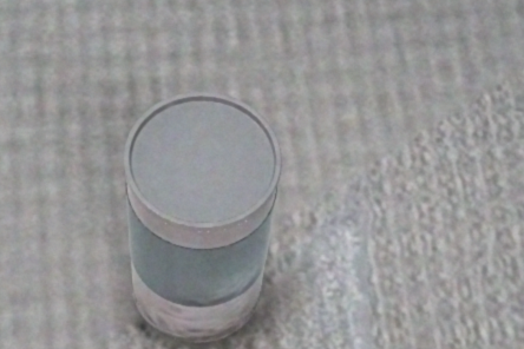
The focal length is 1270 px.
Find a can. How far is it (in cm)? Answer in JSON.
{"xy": [178, 226], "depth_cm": 32.5}
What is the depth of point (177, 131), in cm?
33.7
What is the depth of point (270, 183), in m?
0.329
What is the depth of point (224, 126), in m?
0.338
